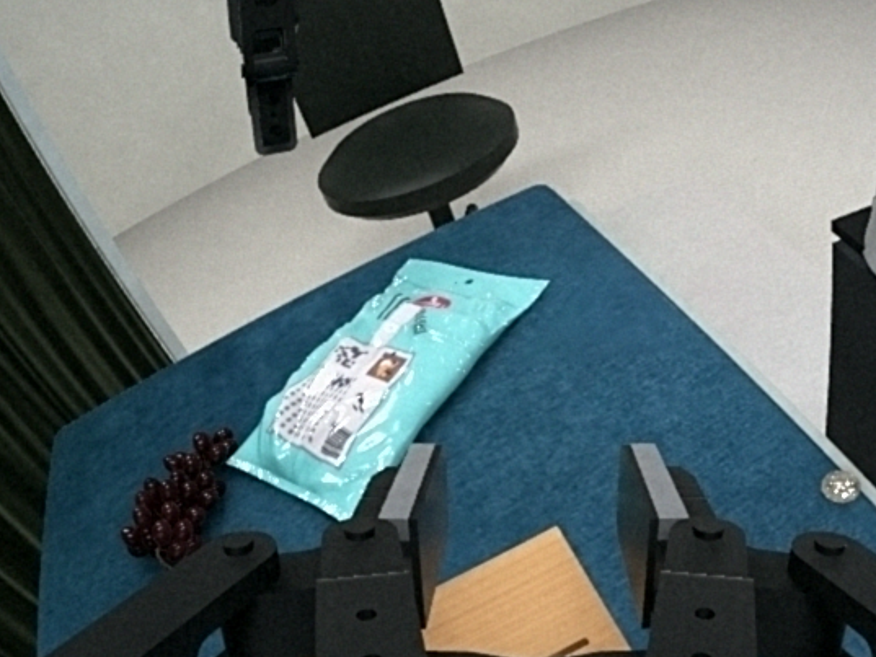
I want to know the distance between the gripper fingertips and the spot at column 325, row 432. I need it in centimetres. No need to be exact.
Approximately 44 cm.
